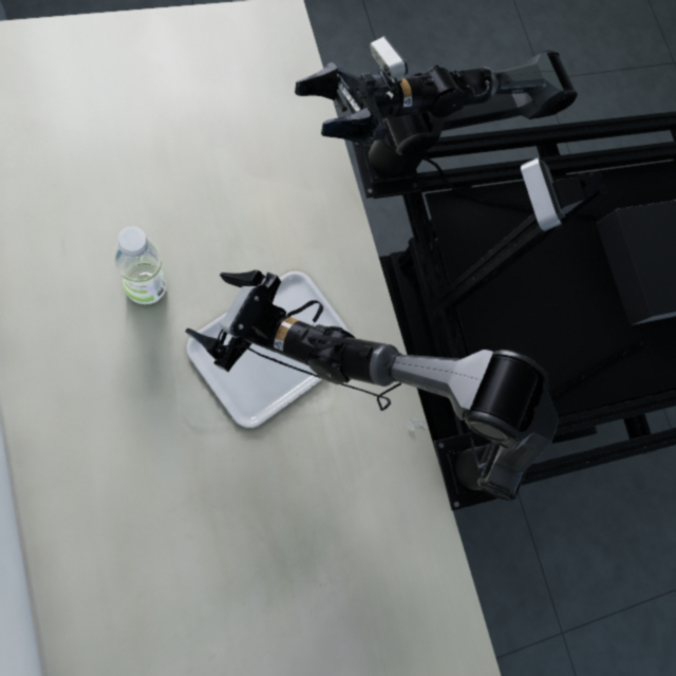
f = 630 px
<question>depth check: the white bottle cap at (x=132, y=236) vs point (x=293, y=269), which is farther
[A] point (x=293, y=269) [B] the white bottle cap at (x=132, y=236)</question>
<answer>A</answer>
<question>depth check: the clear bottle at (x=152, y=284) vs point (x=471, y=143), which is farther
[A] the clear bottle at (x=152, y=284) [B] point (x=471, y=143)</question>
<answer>B</answer>
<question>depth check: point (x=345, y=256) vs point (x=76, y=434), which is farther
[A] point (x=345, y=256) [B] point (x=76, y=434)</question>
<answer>A</answer>
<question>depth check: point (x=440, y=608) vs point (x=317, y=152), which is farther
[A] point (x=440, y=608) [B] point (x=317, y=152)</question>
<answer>B</answer>
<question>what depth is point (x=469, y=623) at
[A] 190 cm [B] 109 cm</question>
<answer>B</answer>
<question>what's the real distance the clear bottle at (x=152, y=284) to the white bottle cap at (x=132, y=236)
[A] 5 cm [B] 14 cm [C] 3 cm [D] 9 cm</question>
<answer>B</answer>
